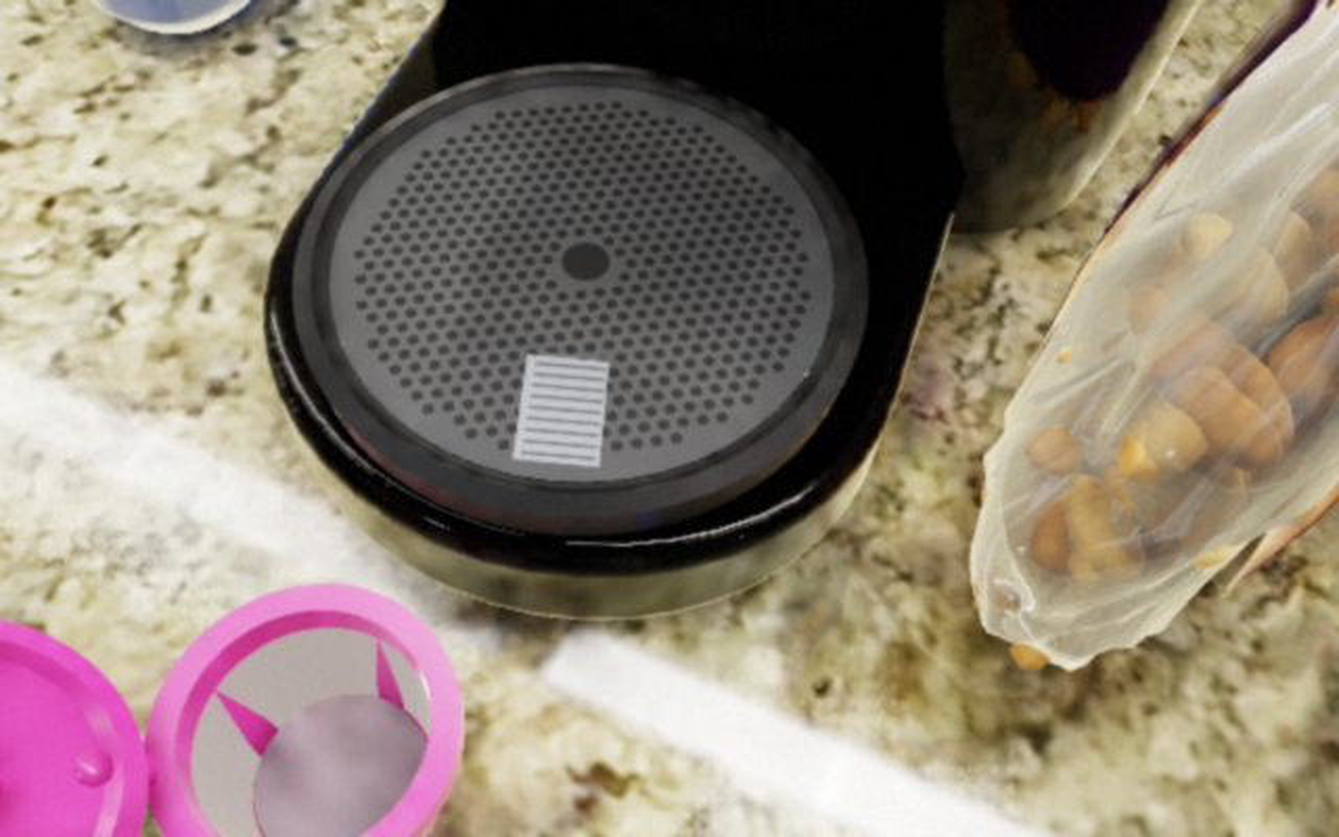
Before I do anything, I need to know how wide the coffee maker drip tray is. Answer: 11.9 centimeters
